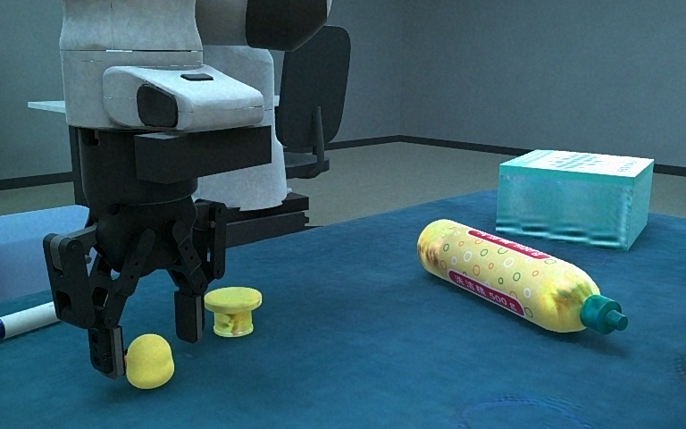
distance to the yellow duck at (153, 359) minus distance to point (95, 96): 6 centimeters
real distance the yellow duck at (153, 359) to the white marker pen at (21, 321): 16 centimeters
distance between the yellow squeeze bottle at (516, 271) and point (190, 155): 32 centimeters
the yellow squeeze bottle at (516, 271) distance from viewpoint: 58 centimeters
lens-to-white marker pen at (21, 321) distance: 56 centimeters
point (190, 155) distance to camera: 38 centimeters
range to point (70, 296): 41 centimeters
